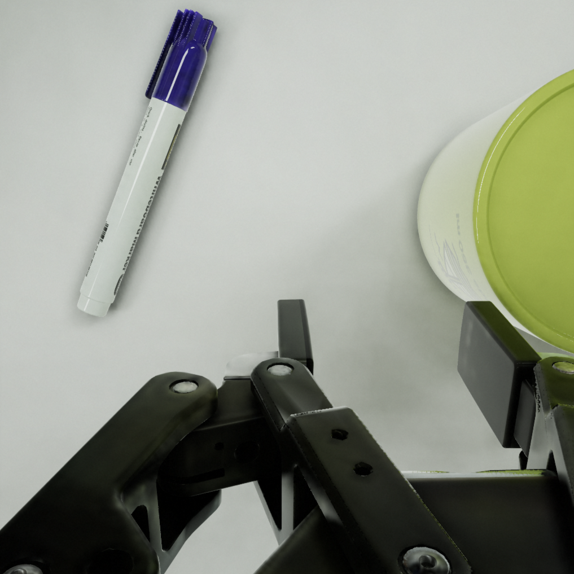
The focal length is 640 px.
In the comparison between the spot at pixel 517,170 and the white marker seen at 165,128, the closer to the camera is the spot at pixel 517,170.
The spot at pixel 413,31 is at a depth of 26.4 cm.
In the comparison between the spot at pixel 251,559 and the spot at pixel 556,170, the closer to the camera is the spot at pixel 556,170.
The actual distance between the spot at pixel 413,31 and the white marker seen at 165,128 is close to 11.0 cm.
